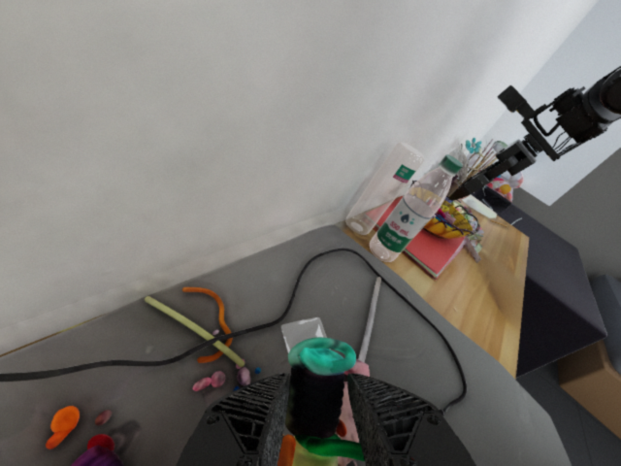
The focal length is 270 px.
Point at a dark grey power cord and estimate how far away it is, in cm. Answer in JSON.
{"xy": [33, 375], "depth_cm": 13.5}
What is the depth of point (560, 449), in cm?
36.6
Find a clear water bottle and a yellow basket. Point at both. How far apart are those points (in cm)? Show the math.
Clear water bottle: pixel (413, 204), depth: about 47.0 cm
Yellow basket: pixel (437, 227), depth: about 67.0 cm
Gap across the image: about 14.0 cm
Depth gap = 67.0 - 47.0 = 20.0 cm
Straight-line distance = sqrt(gap across the image^2 + depth gap^2) = sqrt(14.0^2 + 20.0^2) = 24.4 cm
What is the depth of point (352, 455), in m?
0.113
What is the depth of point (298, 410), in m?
0.134
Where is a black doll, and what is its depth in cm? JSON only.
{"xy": [310, 447], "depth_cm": 12.1}
